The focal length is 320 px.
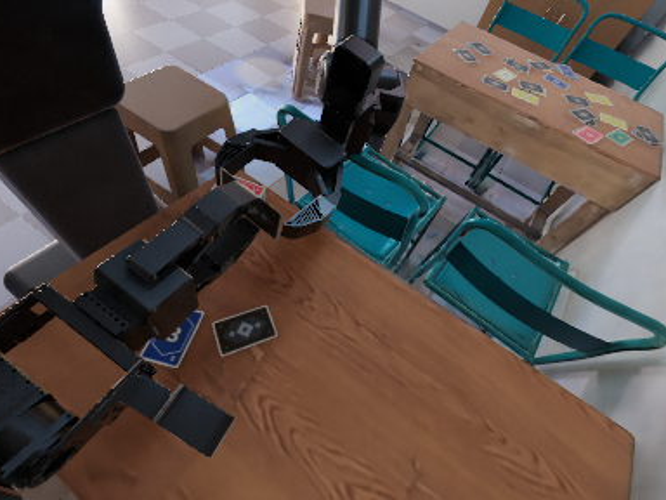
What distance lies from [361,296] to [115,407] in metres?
0.378

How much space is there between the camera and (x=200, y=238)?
0.263 m

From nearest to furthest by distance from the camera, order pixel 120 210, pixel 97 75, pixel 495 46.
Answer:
1. pixel 97 75
2. pixel 120 210
3. pixel 495 46

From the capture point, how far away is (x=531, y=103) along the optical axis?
3.387 ft

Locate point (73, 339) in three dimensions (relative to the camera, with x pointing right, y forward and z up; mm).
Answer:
(-346, 435, -119)

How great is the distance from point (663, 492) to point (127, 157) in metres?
0.935

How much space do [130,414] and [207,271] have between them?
0.229m

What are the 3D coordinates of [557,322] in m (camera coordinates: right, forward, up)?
(0.429, 0.614, -0.138)

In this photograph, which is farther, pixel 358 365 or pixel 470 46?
pixel 470 46

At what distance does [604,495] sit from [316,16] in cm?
199.5

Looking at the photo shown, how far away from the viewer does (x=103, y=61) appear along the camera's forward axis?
439 millimetres

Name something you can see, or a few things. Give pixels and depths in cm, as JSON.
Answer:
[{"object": "card", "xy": [261, 330], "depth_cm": 48.1}, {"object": "teal chair", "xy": [505, 292], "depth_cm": 64.8}]

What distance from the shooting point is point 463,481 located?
0.421 m

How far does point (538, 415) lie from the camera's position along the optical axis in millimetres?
485

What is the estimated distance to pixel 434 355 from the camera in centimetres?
50.9

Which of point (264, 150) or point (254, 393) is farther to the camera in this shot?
point (254, 393)

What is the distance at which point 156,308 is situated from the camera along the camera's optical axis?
239mm

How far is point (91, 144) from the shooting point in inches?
19.73
